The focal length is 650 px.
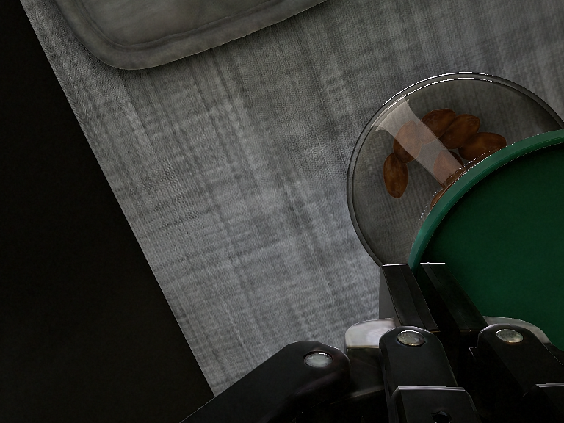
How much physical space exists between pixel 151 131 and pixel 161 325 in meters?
0.10

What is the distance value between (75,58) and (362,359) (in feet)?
0.70

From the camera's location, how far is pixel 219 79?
288 mm

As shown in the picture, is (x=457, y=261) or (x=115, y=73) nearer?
(x=457, y=261)

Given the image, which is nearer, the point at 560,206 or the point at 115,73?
the point at 560,206

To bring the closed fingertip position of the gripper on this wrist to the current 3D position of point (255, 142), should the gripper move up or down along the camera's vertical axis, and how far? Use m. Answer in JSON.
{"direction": "up", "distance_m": 0.055}

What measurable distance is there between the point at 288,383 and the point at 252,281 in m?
0.21

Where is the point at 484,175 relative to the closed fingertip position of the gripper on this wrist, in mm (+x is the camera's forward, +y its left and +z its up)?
(-13, -15, 31)

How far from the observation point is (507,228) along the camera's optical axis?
16.6cm

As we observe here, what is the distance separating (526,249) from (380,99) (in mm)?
140

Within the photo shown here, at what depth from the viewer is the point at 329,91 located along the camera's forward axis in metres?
0.29

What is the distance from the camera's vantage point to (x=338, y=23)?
282 millimetres

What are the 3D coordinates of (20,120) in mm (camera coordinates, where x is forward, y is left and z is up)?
(294, 118, 41)

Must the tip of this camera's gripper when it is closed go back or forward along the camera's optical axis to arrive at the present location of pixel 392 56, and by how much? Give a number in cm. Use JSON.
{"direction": "forward", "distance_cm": 11.8}

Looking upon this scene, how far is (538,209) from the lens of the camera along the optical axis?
0.540 ft

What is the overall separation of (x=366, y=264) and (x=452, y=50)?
0.354ft

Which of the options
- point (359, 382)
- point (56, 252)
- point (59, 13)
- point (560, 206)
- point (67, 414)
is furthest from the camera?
point (67, 414)

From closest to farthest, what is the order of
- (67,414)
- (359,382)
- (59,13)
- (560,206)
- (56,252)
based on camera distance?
1. (359,382)
2. (560,206)
3. (59,13)
4. (56,252)
5. (67,414)

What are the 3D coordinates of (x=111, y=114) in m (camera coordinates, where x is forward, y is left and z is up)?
(0.292, 0.077, 0.043)

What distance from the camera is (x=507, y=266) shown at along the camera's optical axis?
16.9cm

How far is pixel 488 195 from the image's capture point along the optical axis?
163 millimetres

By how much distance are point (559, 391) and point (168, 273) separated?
0.24m

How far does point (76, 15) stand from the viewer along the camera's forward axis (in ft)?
0.89

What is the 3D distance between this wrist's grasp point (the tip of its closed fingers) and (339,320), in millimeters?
162

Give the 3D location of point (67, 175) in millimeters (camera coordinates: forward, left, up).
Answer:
(303, 100, 17)

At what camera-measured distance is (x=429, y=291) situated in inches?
6.08
